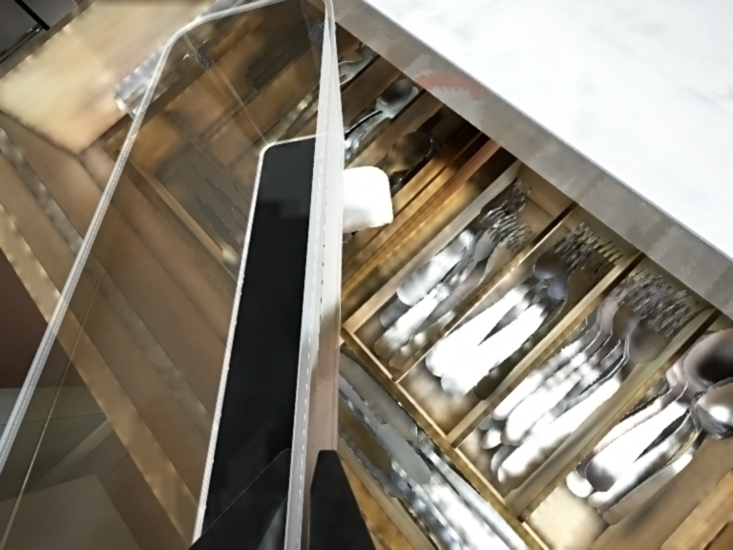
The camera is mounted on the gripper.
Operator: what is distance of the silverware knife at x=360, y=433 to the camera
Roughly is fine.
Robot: 13 inches
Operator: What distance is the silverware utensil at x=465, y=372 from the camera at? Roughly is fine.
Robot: 13 inches
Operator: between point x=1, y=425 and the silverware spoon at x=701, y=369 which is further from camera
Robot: point x=1, y=425
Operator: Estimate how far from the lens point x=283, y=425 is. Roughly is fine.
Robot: 5 inches
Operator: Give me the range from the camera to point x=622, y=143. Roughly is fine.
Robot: 7 inches
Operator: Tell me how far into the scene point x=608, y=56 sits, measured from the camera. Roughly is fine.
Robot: 8 inches
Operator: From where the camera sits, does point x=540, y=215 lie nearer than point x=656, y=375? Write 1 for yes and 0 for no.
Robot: 0
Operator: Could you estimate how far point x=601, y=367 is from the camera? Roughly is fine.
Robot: 12 inches
